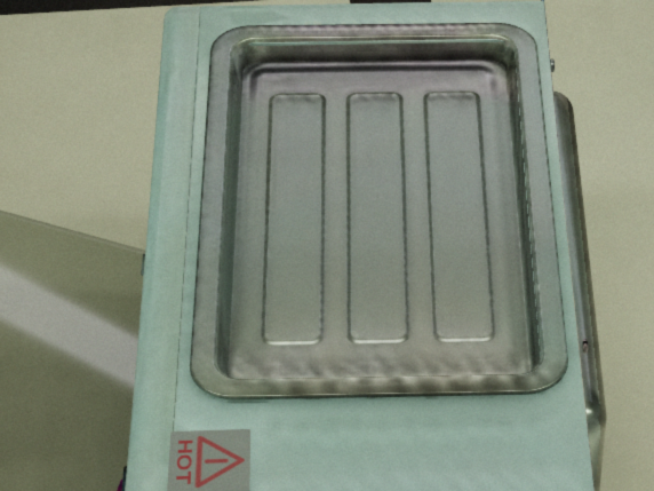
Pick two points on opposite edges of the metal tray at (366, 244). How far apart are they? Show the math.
True span ≈ 15.0 cm
Edges: (200, 213), (553, 208)
Apparent span = sqrt((553 - 200)^2 + (213 - 208)^2) = 353 px
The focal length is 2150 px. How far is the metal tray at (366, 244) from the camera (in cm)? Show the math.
Depth = focal length * true span / apparent span = 2150 * 15.0 / 353 = 91.4 cm
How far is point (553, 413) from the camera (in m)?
0.836
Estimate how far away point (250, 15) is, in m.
1.004
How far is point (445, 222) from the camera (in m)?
0.920
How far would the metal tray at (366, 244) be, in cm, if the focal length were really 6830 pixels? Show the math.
Depth = focal length * true span / apparent span = 6830 * 15.0 / 353 = 290.2 cm
